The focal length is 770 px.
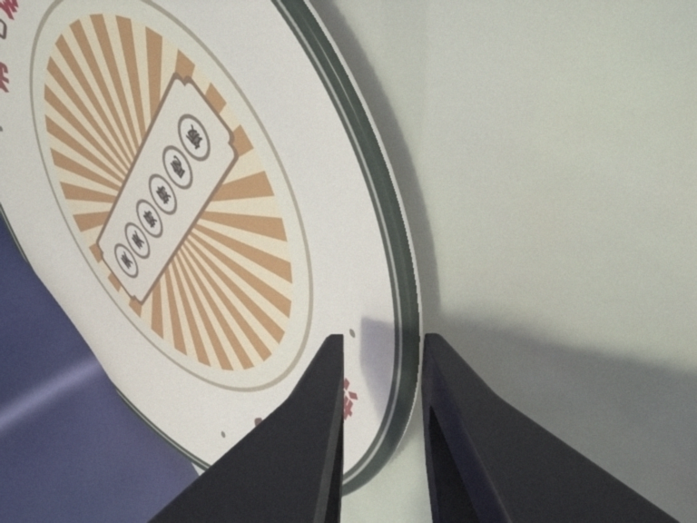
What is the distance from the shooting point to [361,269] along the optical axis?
15.4 centimetres

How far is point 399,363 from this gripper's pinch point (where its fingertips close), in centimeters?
0.4

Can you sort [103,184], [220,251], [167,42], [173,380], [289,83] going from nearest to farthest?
[289,83], [167,42], [220,251], [103,184], [173,380]

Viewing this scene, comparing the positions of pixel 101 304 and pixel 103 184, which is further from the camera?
pixel 101 304

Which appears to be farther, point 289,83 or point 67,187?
point 67,187

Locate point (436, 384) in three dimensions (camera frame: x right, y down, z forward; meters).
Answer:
(0.015, 0.021, 0.132)

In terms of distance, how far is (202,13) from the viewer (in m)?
0.157

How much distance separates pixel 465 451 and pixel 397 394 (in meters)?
0.052

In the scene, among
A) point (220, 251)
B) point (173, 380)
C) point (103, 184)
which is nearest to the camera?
point (220, 251)

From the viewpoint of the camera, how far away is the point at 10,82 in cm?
22.7

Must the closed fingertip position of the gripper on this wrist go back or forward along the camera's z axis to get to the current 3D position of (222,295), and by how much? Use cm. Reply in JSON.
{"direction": "forward", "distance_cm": 4.8}

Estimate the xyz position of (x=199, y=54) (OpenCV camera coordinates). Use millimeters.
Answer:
(-32, -45, 166)

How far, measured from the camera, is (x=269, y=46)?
0.472ft

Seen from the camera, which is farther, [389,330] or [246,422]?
[246,422]

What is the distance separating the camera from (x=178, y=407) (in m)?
0.244

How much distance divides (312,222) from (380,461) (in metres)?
0.057

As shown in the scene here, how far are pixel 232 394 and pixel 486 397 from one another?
0.392ft

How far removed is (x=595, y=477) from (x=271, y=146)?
3.86 inches

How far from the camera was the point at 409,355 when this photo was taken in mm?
153

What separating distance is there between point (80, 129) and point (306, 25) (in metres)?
0.107

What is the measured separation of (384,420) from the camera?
169mm

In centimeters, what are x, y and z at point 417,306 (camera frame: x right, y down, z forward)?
(1.3, 0.9, 14.7)

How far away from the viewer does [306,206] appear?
0.164m

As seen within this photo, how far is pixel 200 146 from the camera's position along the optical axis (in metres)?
0.181

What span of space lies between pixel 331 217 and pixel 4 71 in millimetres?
129

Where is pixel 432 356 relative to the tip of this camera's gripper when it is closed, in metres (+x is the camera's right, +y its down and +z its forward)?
(0.008, -0.002, -0.018)

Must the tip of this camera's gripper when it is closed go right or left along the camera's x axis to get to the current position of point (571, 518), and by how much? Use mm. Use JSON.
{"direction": "right", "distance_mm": 17}
